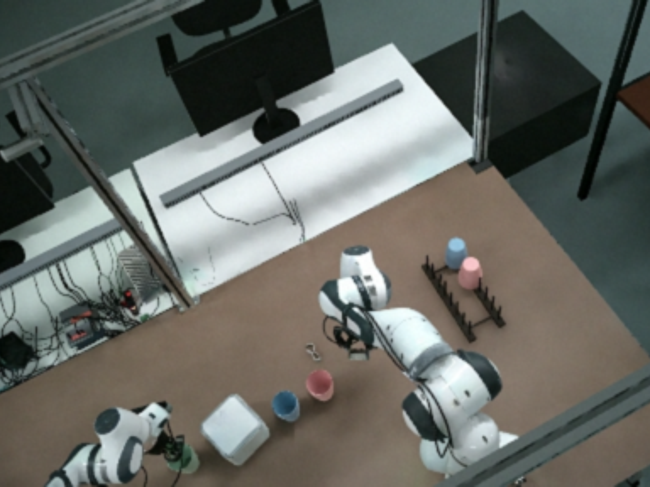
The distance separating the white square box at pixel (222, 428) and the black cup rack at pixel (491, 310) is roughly 0.9 m.
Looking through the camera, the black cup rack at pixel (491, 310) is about 2.2 m away.
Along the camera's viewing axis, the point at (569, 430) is 0.9 m out.
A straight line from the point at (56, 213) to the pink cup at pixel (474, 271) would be 1.7 m long.
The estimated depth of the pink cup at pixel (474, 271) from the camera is 2.2 m.
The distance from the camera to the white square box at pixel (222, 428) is 2.0 m.
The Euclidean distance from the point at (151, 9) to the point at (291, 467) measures 1.4 m.
